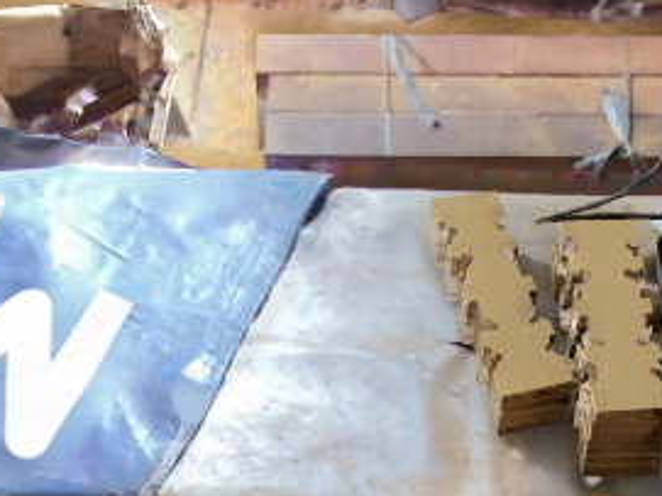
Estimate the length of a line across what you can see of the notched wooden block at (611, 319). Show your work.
Physical span ≈ 5.7 cm
Edges: (588, 324), (651, 313)
Span in pixels = √((651 − 588)² + (324 − 313)²) = 64 px
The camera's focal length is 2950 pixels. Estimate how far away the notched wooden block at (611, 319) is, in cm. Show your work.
Depth = focal length × physical span / span in pixels = 2950 × 5.7 / 64 = 262.7 cm
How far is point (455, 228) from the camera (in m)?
2.669
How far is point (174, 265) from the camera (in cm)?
271.4
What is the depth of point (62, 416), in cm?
259.2
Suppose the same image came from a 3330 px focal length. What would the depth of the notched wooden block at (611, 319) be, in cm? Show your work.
Depth = focal length × physical span / span in pixels = 3330 × 5.7 / 64 = 296.6 cm
